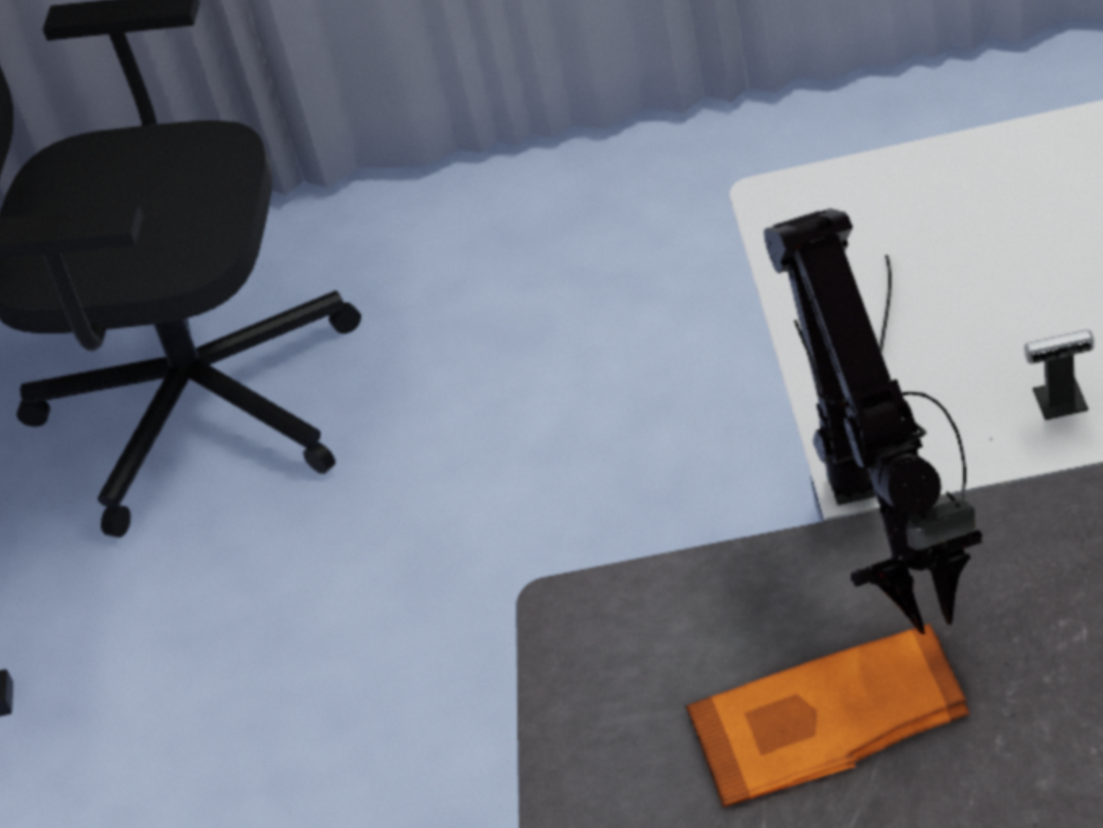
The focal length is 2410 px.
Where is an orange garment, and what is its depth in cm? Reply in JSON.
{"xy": [789, 747], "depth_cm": 278.8}
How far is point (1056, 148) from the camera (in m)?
3.530
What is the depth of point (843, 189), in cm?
351.3
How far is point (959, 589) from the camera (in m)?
2.949
